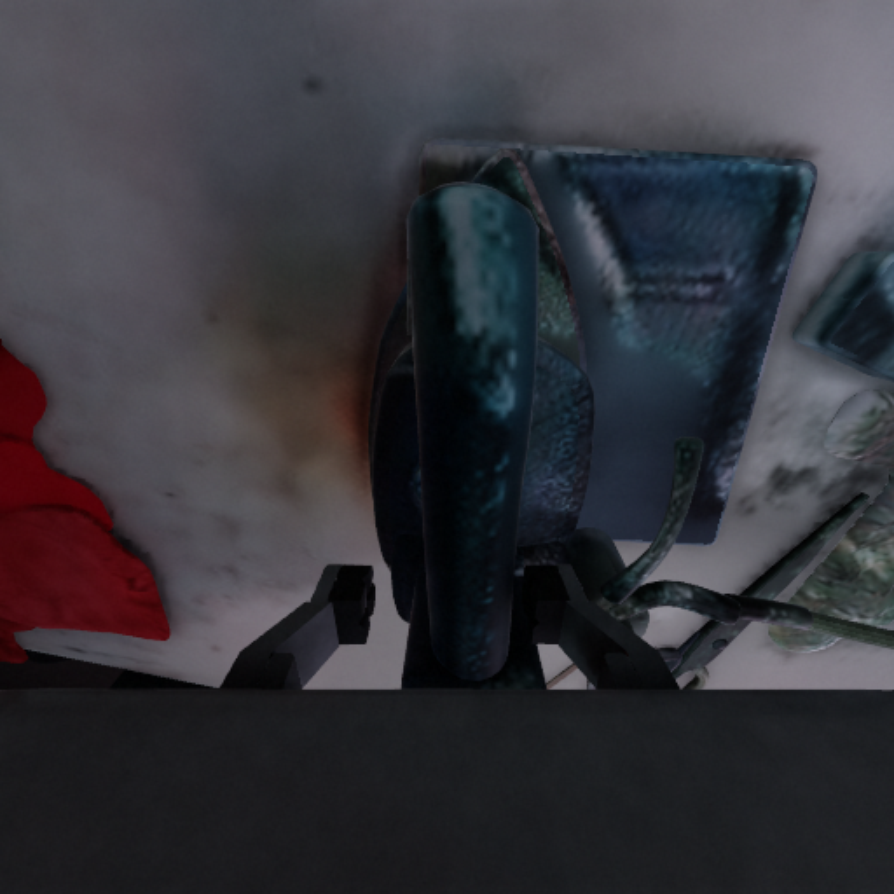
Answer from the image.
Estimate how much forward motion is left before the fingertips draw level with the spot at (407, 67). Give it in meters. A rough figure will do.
0.11 m
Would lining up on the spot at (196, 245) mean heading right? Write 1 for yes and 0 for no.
0
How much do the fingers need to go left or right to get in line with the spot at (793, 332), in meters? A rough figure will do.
0.19 m right
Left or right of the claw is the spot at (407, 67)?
Left
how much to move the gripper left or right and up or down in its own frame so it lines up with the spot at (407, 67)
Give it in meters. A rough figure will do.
0.02 m left, 0.18 m up
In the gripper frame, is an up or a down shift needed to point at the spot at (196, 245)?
Up
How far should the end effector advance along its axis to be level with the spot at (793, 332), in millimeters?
110 mm
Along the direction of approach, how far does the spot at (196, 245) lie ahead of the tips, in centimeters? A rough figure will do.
11 cm
